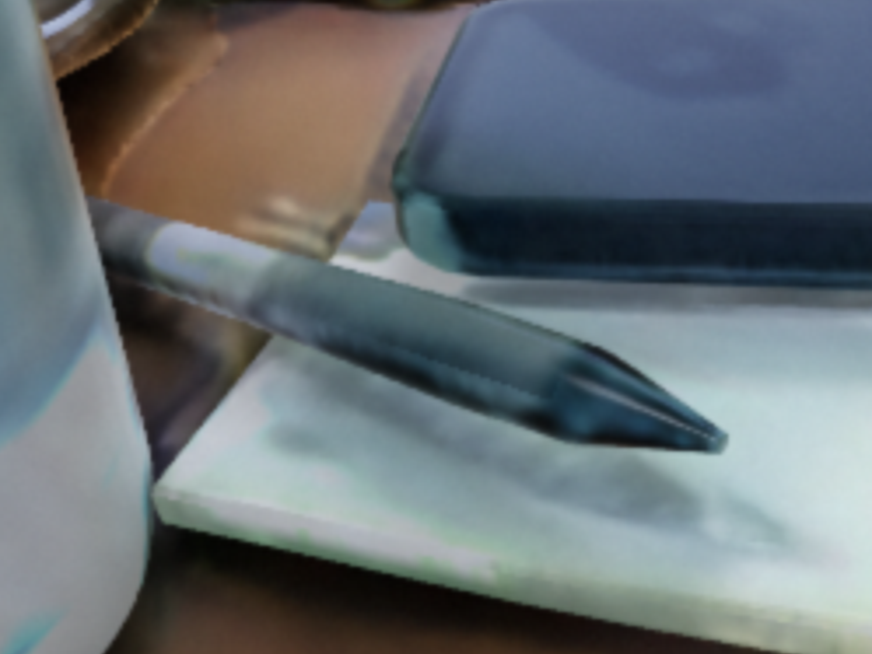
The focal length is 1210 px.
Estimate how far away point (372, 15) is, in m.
0.24
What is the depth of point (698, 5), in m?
0.20
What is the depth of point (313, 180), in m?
0.20
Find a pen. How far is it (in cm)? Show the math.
Location: (530, 382)
Edge pixels: (386, 377), (418, 287)
Size in pixels = √((418 − 386)² + (377 − 287)²) = 96 px
Actual size ≈ 1.0 cm
Distance = focal length × actual size / size in pixels = 1210 × 1.0 / 96 = 12.6 cm
